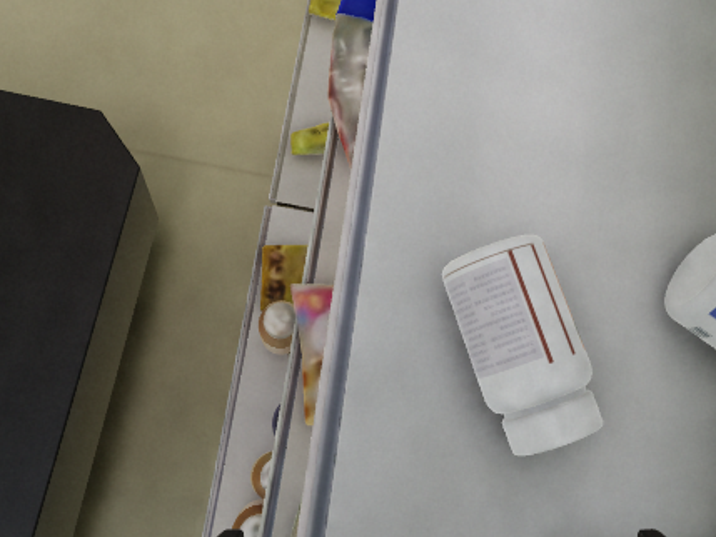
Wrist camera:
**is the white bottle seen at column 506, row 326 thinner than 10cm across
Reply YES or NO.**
YES

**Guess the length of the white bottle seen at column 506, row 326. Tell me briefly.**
close to 6.8cm

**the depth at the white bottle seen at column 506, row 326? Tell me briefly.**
Roughly 28.0cm.

